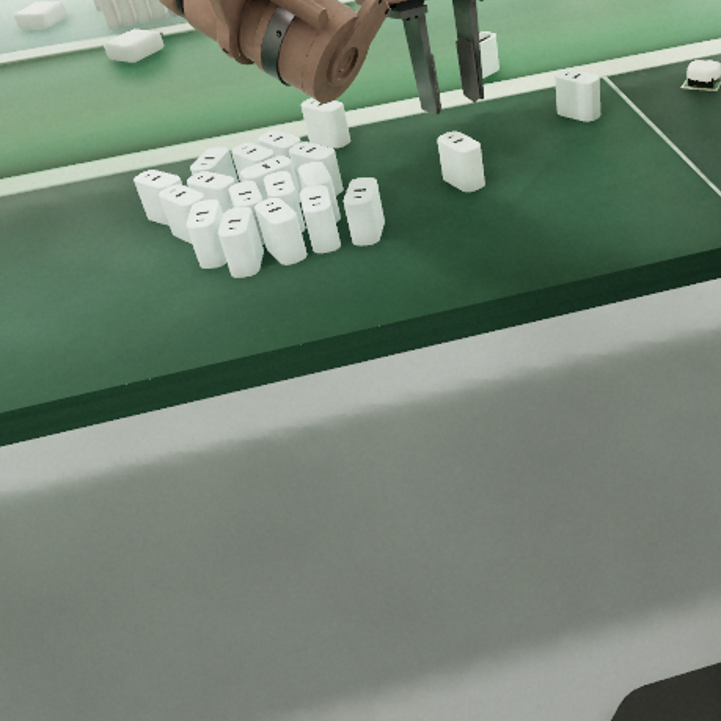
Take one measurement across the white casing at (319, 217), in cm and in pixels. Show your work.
Actual size ≈ 5.8 cm
Edge pixels: (312, 187), (328, 251)
Size in the image = √((328 − 312)² + (251 − 187)²) = 66 px
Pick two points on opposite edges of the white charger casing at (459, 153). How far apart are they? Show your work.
Actual size ≈ 5.6 cm
Edge pixels: (457, 132), (464, 191)
Size in the image = √((464 − 457)² + (191 − 132)²) = 59 px
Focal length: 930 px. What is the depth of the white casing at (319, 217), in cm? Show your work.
Depth = focal length × actual size ÷ size in the image = 930 × 5.8 ÷ 66 = 81.7 cm
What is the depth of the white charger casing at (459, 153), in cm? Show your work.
Depth = focal length × actual size ÷ size in the image = 930 × 5.6 ÷ 59 = 88.3 cm
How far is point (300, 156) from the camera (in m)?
0.864
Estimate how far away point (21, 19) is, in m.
1.388
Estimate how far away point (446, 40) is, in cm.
118.8
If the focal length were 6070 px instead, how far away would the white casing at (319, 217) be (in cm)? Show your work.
Depth = focal length × actual size ÷ size in the image = 6070 × 5.8 ÷ 66 = 533.4 cm
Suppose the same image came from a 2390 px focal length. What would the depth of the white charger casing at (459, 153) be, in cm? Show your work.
Depth = focal length × actual size ÷ size in the image = 2390 × 5.6 ÷ 59 = 226.8 cm
